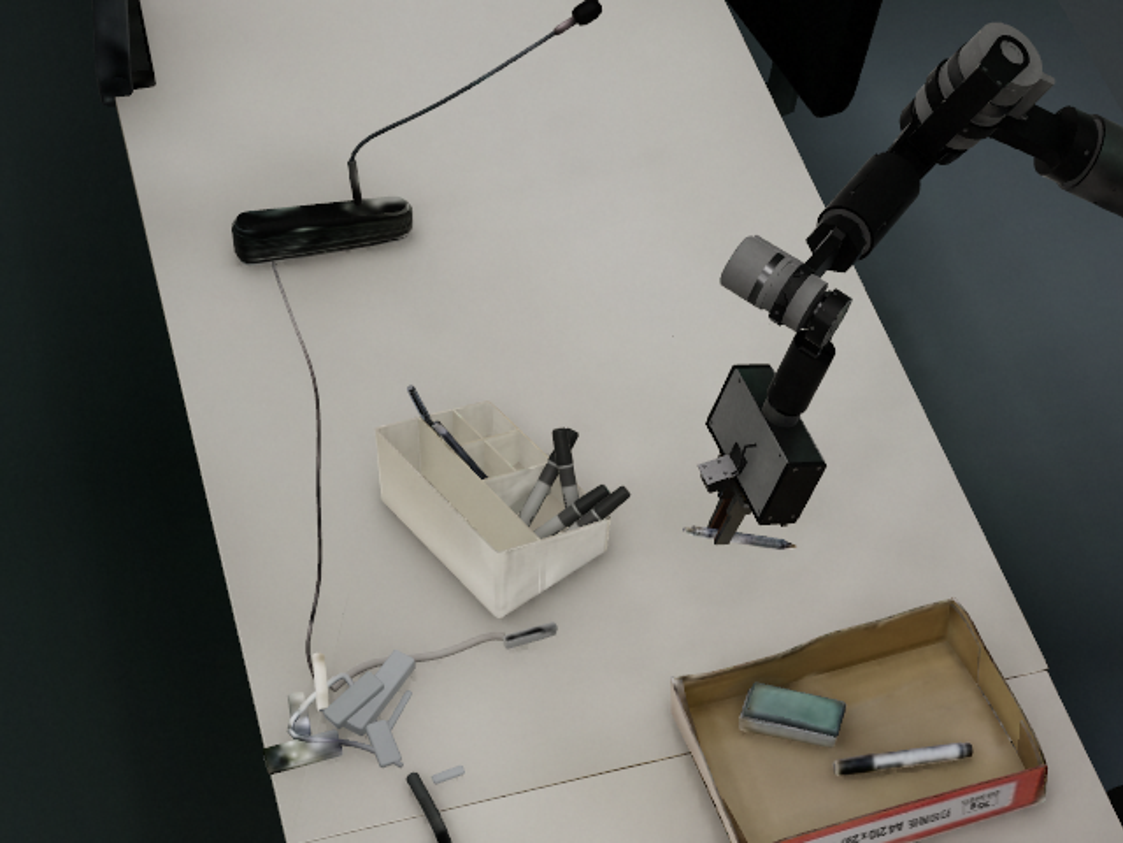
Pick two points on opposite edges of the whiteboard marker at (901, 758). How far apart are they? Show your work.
Physical span ≈ 15.1 cm
Opposite edges: (833, 767), (973, 750)
Span in the image = √((973 - 833)² + (767 - 750)²) = 141 px
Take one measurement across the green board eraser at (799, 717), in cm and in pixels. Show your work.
Physical span ≈ 10.3 cm
Opposite edges: (744, 705), (840, 726)
Span in the image = √((840 - 744)² + (726 - 705)²) = 98 px
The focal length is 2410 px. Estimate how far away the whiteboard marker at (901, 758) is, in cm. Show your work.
Depth = focal length × physical span / span in the image = 2410 × 15.1 / 141 = 258.1 cm
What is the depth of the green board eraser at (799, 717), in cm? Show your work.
Depth = focal length × physical span / span in the image = 2410 × 10.3 / 98 = 253.3 cm
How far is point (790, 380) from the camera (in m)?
2.301
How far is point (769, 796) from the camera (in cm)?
250.4
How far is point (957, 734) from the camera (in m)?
2.566
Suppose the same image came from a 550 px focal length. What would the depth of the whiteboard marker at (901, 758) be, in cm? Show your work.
Depth = focal length × physical span / span in the image = 550 × 15.1 / 141 = 58.9 cm
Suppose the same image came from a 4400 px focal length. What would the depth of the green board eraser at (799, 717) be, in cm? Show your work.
Depth = focal length × physical span / span in the image = 4400 × 10.3 / 98 = 462.4 cm
